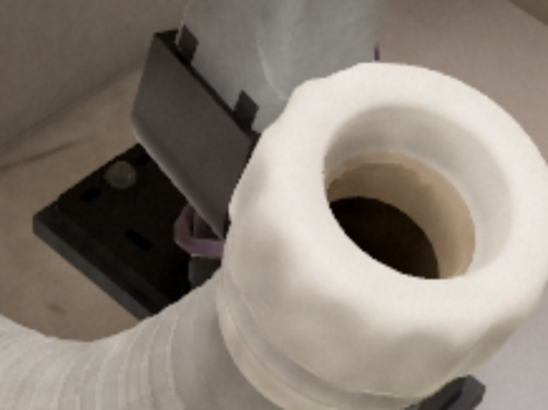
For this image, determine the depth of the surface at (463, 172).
9.3 inches.

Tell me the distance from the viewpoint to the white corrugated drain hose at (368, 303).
8.3 inches.

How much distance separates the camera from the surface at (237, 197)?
9.1 inches.

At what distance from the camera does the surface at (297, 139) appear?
8.7 inches.

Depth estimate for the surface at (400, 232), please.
9.9 inches.

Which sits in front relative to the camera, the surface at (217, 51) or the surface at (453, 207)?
The surface at (453, 207).

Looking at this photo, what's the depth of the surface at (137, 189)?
28.6 inches.

